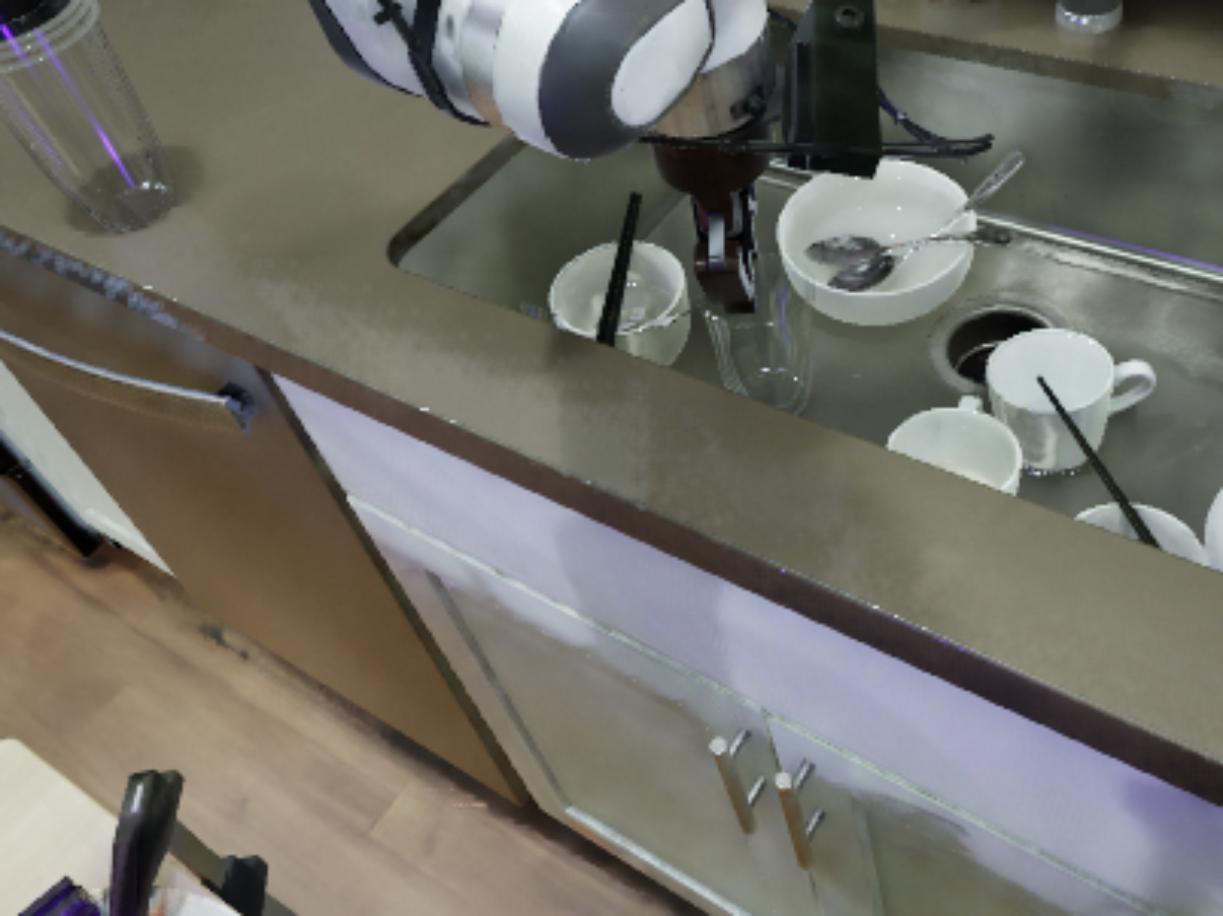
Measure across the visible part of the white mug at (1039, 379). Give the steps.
Real size ≈ 9.5 cm
Edge pixels: (1000, 347), (1104, 433)
Size in pixels = √((1104 − 1000)² + (433 − 347)²) = 135 px
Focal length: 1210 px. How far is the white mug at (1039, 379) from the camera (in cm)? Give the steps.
Distance = focal length × real size ÷ size in pixels = 1210 × 9.5 ÷ 135 = 85.1 cm
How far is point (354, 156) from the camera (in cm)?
96.7
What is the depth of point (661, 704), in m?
0.929
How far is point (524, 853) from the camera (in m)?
1.488
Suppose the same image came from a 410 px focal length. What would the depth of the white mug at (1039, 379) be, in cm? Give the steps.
Distance = focal length × real size ÷ size in pixels = 410 × 9.5 ÷ 135 = 28.9 cm
